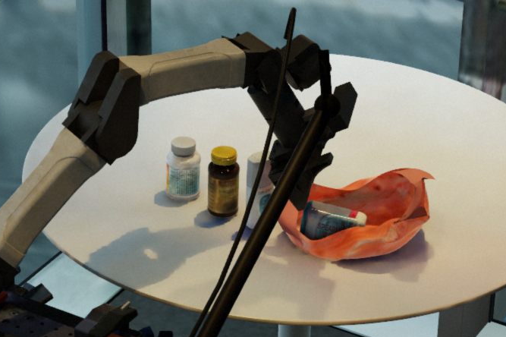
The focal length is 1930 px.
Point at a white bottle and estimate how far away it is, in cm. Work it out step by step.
Position in the image: (183, 166)
Edge pixels: (166, 175), (200, 175)
Apparent span = 200 − 166 = 34 px
Physical span ≈ 5.4 cm
Distance = focal length × physical span ÷ apparent span = 1930 × 5.4 ÷ 34 = 306.5 cm
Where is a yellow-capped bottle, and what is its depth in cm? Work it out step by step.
Position in the image: (229, 178)
Edge pixels: (207, 189), (238, 189)
Apparent span = 238 − 207 = 31 px
Physical span ≈ 4.9 cm
Distance = focal length × physical span ÷ apparent span = 1930 × 4.9 ÷ 31 = 305.1 cm
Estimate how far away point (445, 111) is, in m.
3.390
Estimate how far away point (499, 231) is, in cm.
303.5
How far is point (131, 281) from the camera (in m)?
2.877
